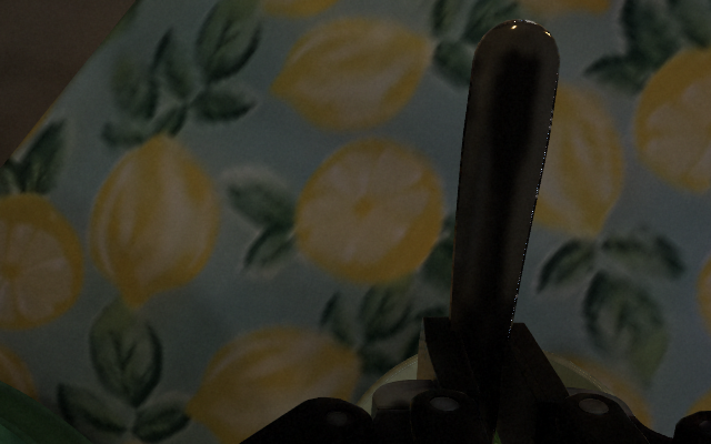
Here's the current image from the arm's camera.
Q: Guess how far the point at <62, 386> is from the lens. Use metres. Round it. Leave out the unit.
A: 0.40
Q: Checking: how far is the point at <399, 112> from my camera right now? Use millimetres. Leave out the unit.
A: 401
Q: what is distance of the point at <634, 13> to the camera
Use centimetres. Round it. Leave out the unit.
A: 40
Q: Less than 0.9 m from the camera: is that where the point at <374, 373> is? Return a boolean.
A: True
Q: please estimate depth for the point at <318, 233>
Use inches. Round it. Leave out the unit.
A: 16
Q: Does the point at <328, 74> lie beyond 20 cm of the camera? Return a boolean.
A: True
